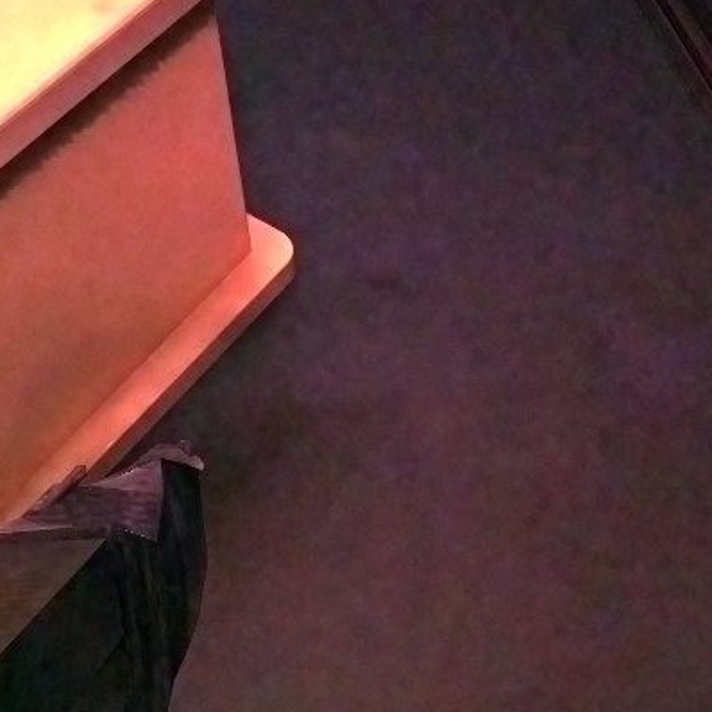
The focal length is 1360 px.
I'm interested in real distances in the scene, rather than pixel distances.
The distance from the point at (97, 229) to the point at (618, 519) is 13.1 cm.
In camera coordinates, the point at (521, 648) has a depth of 29.0 cm.
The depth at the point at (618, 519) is 30.7 cm.
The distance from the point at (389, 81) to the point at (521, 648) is 17.4 cm.
